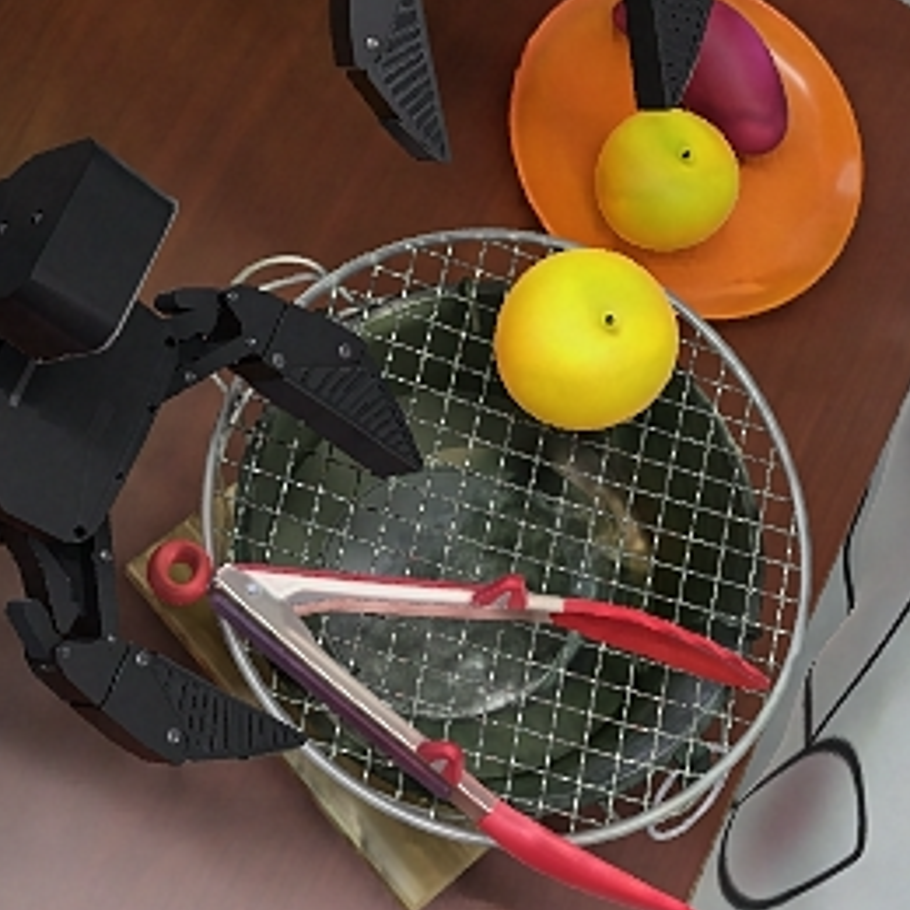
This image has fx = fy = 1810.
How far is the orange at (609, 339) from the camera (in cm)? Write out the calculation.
Physical size ≈ 7.4 cm
Edges: (493, 339), (679, 339)
Size in pixels = 679 - 493 = 186 px
Depth = focal length × physical size / size in pixels = 1810 × 7.4 / 186 = 72.0 cm
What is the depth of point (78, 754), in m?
0.86
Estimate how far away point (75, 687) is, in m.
0.57
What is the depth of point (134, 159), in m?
0.92
